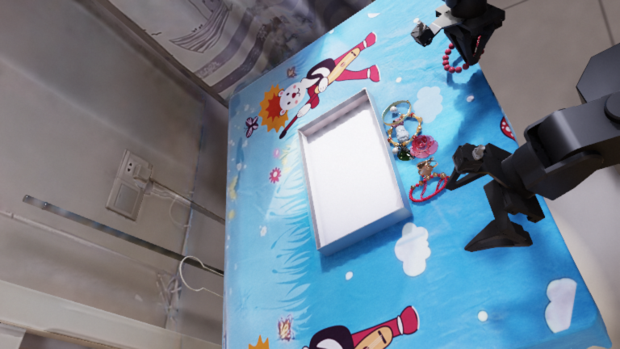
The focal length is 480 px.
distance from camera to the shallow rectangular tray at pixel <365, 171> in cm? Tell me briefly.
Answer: Roughly 90.5 cm from the viewpoint.
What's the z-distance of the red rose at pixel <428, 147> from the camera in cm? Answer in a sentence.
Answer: It's 83.1 cm away.
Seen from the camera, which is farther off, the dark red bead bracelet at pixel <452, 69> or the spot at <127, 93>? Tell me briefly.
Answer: The spot at <127, 93>.
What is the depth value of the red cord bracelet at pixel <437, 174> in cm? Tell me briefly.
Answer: Roughly 80.2 cm from the viewpoint.
